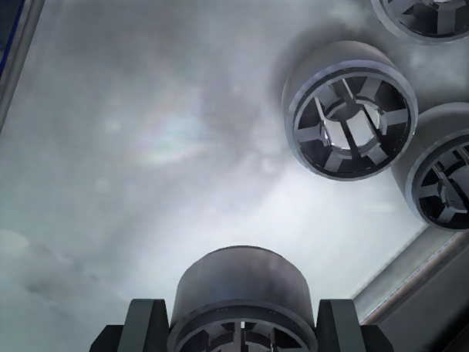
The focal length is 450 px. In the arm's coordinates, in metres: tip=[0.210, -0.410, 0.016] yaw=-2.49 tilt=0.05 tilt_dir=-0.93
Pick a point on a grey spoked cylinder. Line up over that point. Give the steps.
Grey spoked cylinder: pixel (331, 65)
Going straight down, the gripper lands at: (243, 183)
Offset right in the image ≈ 0.022 m
Offset up in the image ≈ 0.049 m
Image right, in the arm's axes = (cos(yaw), sin(yaw)) = (cos(-2.49), sin(-2.49)) = (-0.795, -0.606)
Image up, in the arm's axes = (-sin(yaw), cos(yaw)) = (0.606, -0.795)
Move = offset right × image right + offset up × image up = 0.022 × (-0.795, -0.606) + 0.049 × (0.606, -0.795) = (0.012, -0.052) m
Goal = tip + move = (0.210, -0.410) + (0.012, -0.052) = (0.222, -0.462) m
Length of the move = √(0.012² + (-0.052)²) = 0.053 m
Lined up to begin with (within 0.02 m)? 0.053 ≥ 0.02, so no
